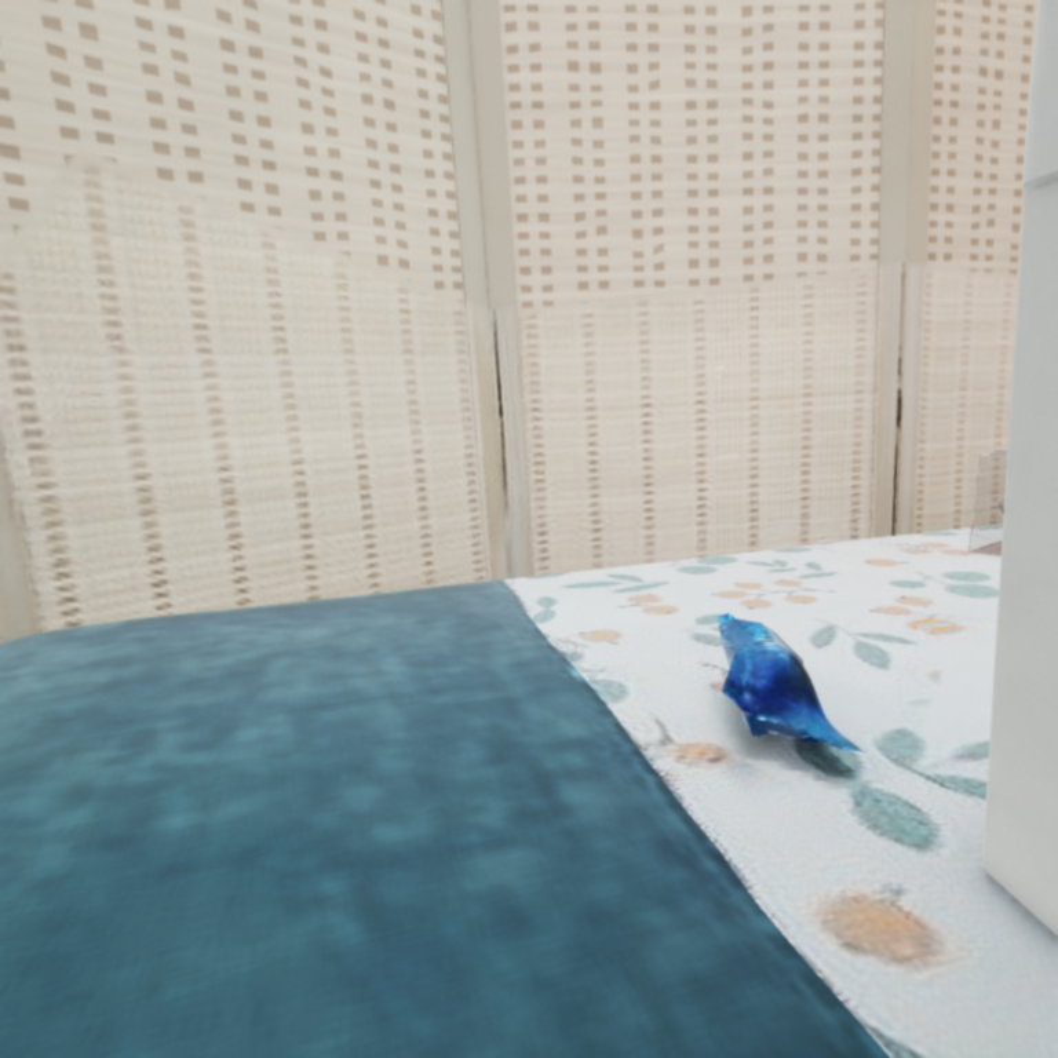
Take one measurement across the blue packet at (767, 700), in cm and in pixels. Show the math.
Physical size ≈ 3.1 cm
Endpoints: (744, 716), (807, 673)
Apparent size = sqrt((807 - 744)^2 + (716 - 673)^2) = 76 px
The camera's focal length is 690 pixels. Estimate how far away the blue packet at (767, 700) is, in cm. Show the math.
Depth = focal length * physical size / apparent size = 690 * 3.1 / 76 = 28.1 cm
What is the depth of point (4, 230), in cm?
51.8
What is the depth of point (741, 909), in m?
0.191
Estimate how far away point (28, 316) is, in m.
0.532
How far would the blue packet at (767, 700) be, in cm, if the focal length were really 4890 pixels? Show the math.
Depth = focal length * physical size / apparent size = 4890 * 3.1 / 76 = 199.5 cm
